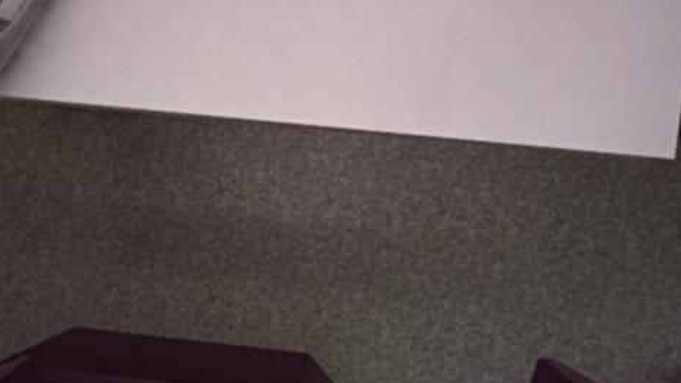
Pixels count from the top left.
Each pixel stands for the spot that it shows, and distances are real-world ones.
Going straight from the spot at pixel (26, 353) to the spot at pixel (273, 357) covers 421 mm.
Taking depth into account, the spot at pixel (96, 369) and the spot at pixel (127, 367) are 46 mm apart.
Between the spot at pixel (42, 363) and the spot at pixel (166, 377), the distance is 205 mm.
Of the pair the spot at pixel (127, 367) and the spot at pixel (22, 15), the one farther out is the spot at pixel (127, 367).
